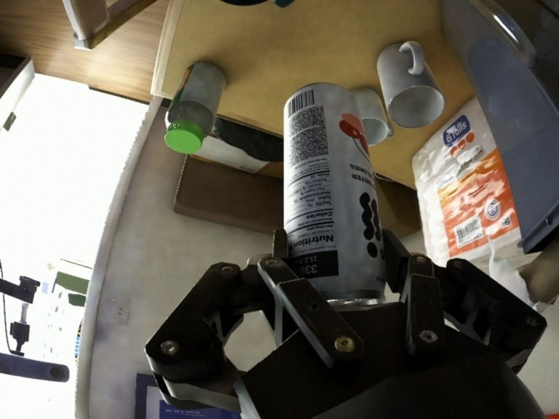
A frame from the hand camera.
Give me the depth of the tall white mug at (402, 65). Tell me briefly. Approximately 347 mm.
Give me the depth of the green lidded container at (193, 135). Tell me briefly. Approximately 393 mm.
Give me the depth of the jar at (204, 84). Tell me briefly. Approximately 418 mm.
